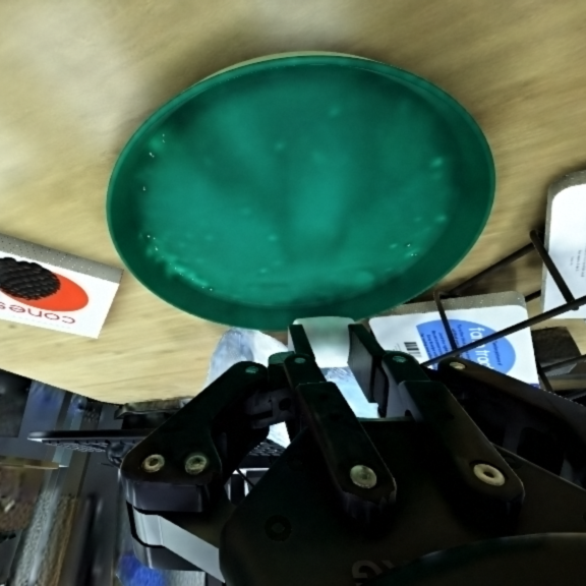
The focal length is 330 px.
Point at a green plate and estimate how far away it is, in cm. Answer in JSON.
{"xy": [198, 207], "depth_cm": 17.0}
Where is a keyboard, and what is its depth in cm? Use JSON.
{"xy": [84, 441], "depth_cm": 52.3}
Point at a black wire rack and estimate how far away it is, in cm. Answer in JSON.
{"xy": [535, 235], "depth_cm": 18.1}
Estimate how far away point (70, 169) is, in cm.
15.7
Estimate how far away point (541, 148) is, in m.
0.146
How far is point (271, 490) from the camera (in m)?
0.070
